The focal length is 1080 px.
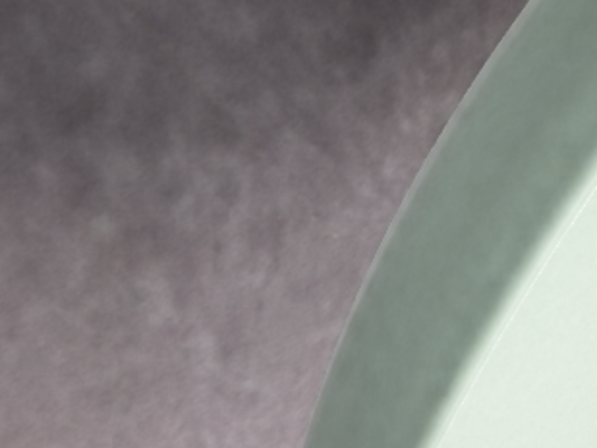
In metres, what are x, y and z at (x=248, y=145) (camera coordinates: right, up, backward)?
(-0.011, 0.018, -0.243)

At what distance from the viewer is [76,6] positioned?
0.196m

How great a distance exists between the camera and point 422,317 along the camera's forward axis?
0.282 ft

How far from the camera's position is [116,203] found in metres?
0.231

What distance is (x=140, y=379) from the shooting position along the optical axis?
0.885ft

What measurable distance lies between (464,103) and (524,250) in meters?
0.020

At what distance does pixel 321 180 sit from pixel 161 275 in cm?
4.6

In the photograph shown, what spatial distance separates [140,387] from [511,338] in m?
0.145

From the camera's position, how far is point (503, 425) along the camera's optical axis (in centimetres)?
16.0

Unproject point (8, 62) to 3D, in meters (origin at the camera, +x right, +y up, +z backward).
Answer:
(-0.054, 0.030, -0.195)

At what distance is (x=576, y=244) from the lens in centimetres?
14.2

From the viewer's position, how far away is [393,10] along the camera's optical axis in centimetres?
24.3

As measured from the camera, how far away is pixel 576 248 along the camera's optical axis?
5.63 inches

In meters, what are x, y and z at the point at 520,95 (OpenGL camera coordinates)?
(0.017, 0.010, -0.083)

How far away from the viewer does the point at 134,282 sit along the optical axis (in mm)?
248
